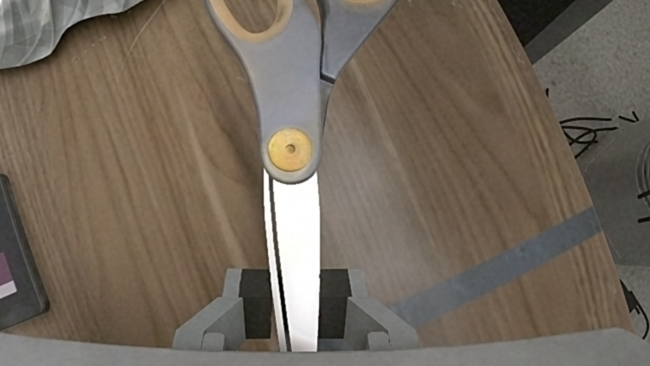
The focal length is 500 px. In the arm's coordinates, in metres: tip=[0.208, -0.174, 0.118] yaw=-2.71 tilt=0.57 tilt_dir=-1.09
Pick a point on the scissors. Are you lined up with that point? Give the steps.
Scissors: at (290, 144)
Spot straight below the gripper: (298, 262)
Offset right in the image: about -0.001 m
Offset up in the image: about 0.044 m
Image right, in the arm's axes = (cos(yaw), sin(yaw)) = (cos(-2.71), sin(-2.71)) = (-0.908, -0.418)
Image up, in the arm's axes = (-sin(yaw), cos(yaw)) = (0.418, -0.908)
Move = offset right * image right + offset up * image up = -0.001 * (-0.908, -0.418) + 0.044 * (0.418, -0.908) = (0.019, -0.040) m
Goal = tip + move = (0.208, -0.174) + (0.019, -0.040) = (0.227, -0.214) m
Distance to move = sqrt(0.019^2 + (-0.040)^2) = 0.044 m
Lined up (within 0.02 m)? 0.044 >= 0.02, so no
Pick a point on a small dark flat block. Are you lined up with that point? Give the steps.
Small dark flat block: at (2, 277)
Spot straight below the gripper: (298, 262)
Offset right in the image: about -0.189 m
Offset up in the image: about -0.014 m
Image right, in the arm's axes = (cos(yaw), sin(yaw)) = (cos(-2.71), sin(-2.71)) = (-0.908, -0.418)
Image up, in the arm's axes = (-sin(yaw), cos(yaw)) = (0.418, -0.908)
Move = offset right * image right + offset up * image up = -0.189 * (-0.908, -0.418) + (-0.014) * (0.418, -0.908) = (0.166, 0.092) m
Goal = tip + move = (0.208, -0.174) + (0.166, 0.092) = (0.374, -0.082) m
Distance to move = sqrt(0.166^2 + 0.092^2) = 0.190 m
Lined up (within 0.02 m)? 0.190 >= 0.02, so no
